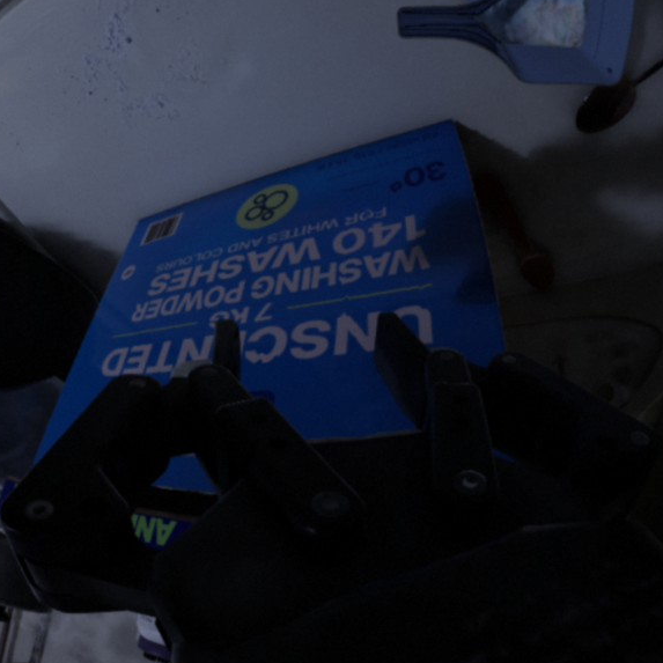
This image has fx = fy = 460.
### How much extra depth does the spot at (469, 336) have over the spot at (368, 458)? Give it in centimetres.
about 11.0 cm

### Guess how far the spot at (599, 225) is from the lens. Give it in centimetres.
about 36.6 cm

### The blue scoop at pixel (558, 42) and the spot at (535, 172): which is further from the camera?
the spot at (535, 172)

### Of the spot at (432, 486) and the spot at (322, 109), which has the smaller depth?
the spot at (432, 486)

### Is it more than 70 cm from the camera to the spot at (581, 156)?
no

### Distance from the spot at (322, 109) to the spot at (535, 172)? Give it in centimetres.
about 17.6 cm

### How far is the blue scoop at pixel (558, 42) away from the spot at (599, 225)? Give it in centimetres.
about 20.6 cm

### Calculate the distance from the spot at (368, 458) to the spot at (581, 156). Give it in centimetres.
about 32.5 cm

